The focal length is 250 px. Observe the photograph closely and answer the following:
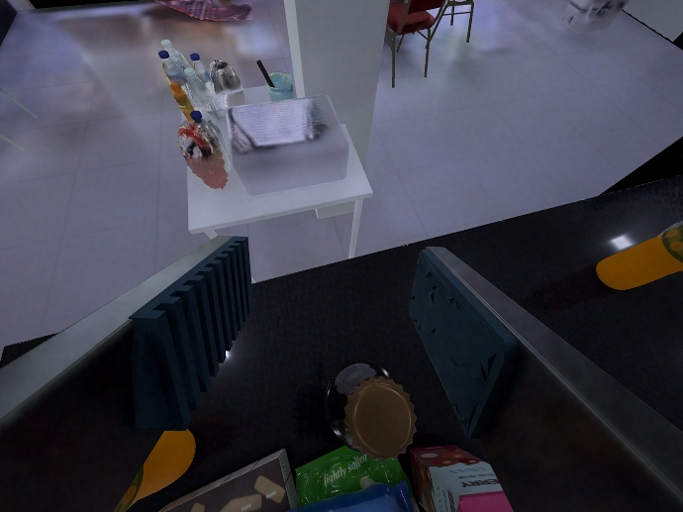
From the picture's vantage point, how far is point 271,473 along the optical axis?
0.212m

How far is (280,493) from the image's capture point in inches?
8.11

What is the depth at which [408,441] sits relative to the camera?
9.8 centimetres

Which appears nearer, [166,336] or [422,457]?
[166,336]

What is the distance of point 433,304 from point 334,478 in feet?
0.789

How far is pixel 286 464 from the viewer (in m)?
0.231

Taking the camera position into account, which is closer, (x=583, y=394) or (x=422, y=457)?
(x=583, y=394)

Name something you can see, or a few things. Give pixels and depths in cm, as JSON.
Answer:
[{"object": "orange juice bottle", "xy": [630, 273], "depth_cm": 30.4}]

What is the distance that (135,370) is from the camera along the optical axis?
3.5 centimetres

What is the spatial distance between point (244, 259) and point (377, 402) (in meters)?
0.080

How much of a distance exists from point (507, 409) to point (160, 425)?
55 millimetres

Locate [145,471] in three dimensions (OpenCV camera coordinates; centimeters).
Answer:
(-14.1, 15.6, 17.5)

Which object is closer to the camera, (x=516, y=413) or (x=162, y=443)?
(x=516, y=413)

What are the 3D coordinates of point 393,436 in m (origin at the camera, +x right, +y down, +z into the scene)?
(0.020, 0.073, 0.098)

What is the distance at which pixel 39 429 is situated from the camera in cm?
2.4

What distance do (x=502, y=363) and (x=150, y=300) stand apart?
0.055 m

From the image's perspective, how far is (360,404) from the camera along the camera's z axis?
103mm

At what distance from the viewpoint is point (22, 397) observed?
2.4cm
